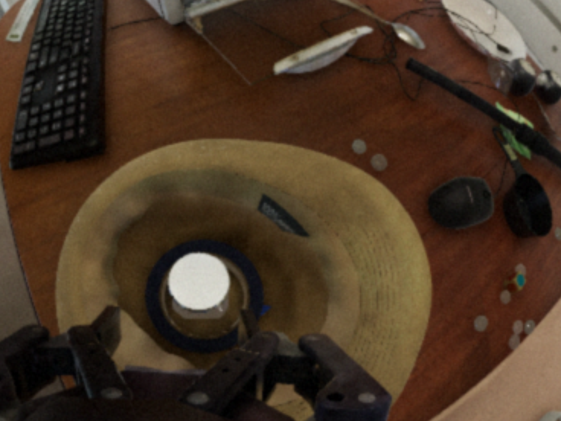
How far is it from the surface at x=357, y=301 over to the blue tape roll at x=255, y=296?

My estimate is 10.3cm.

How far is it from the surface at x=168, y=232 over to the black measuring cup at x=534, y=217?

My estimate is 50.6cm.

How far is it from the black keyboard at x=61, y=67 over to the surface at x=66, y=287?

My estimate is 32.2cm.

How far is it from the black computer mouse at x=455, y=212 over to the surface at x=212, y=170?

My estimate is 29.7cm.

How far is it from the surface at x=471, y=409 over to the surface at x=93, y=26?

My estimate is 73.6cm.

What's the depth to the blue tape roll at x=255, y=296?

I'd say 30.9cm.

